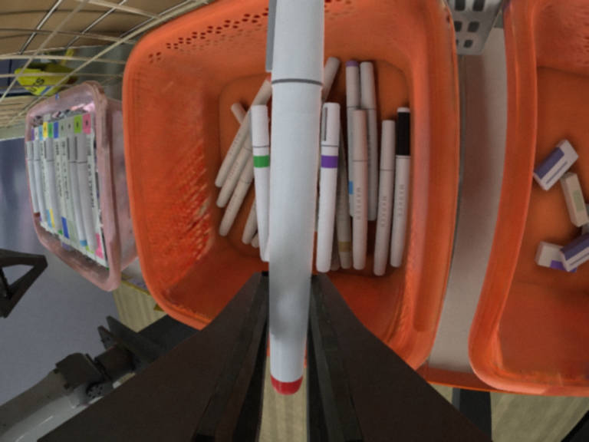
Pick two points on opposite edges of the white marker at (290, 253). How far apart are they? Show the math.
Actual size: about 1.3 cm
Opposite edges: (269, 253), (312, 254)
Size in the image = sqrt((312 - 269)^2 + (254 - 253)^2) = 43 px
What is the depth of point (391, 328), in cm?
19.8
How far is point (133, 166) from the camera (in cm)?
23.3
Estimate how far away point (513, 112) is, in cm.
10.8
